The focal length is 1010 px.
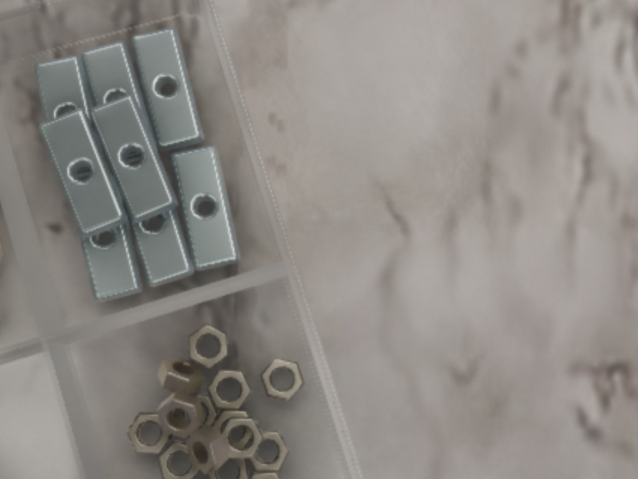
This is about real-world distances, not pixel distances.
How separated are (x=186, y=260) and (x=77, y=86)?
43 mm

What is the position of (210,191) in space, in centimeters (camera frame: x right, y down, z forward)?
(-2.2, -1.0, 21.0)

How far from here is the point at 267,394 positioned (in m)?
0.205

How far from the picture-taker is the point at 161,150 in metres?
0.214

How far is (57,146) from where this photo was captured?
0.676ft

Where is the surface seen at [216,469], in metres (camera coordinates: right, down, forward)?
(-0.020, 0.045, 0.200)

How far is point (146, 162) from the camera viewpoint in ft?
0.676

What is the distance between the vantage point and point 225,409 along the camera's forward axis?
0.205m

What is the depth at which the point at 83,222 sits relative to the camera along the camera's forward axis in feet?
0.669

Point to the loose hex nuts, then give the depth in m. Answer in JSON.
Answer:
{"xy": [203, 440], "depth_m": 0.196}

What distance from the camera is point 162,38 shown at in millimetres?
214

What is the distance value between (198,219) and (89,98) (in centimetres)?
3.4

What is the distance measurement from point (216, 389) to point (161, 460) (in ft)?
0.058

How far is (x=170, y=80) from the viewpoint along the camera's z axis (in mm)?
214

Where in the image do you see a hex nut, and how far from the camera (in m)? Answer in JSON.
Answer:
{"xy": [281, 362], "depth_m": 0.206}

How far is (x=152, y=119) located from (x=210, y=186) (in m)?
0.019

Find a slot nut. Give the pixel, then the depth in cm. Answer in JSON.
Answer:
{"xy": [66, 131], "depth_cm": 20.6}
